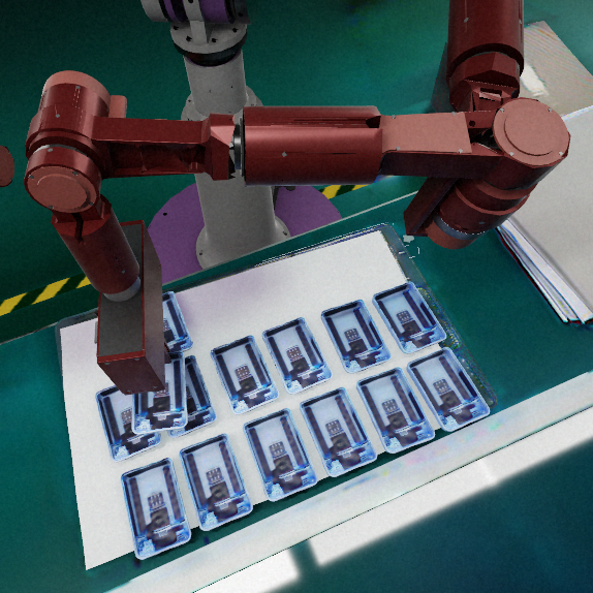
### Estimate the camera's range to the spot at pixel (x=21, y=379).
66.5 cm

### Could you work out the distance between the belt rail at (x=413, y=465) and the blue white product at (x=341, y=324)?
20.8 cm

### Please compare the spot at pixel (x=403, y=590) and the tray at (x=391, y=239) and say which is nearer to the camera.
the spot at pixel (x=403, y=590)

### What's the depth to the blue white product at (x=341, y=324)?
70.0 cm

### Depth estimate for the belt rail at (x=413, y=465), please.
60.2 cm

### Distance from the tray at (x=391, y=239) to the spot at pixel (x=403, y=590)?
47.9 cm

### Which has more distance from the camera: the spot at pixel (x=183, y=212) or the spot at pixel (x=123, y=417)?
the spot at pixel (x=183, y=212)

